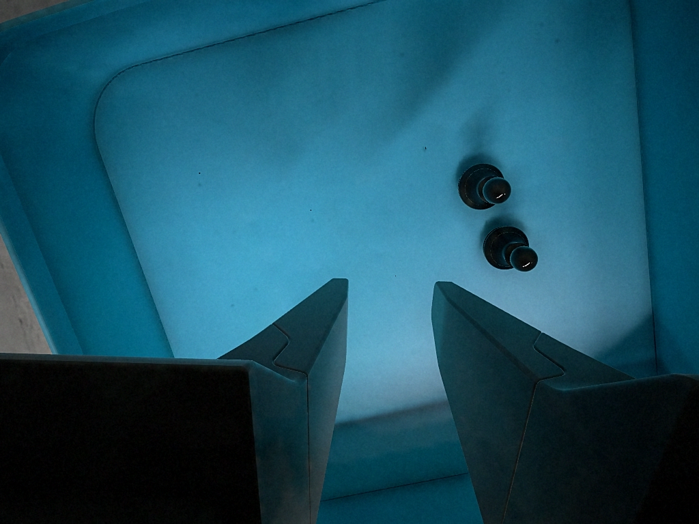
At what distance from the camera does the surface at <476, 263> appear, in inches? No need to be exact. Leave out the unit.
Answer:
6
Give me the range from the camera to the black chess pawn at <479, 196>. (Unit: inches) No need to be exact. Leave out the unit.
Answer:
6
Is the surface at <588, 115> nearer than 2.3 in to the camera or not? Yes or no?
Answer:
No
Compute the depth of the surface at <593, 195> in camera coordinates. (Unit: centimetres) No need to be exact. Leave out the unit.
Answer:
15
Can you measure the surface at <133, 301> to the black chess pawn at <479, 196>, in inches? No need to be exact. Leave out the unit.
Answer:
5
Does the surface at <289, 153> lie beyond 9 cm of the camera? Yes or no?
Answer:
Yes
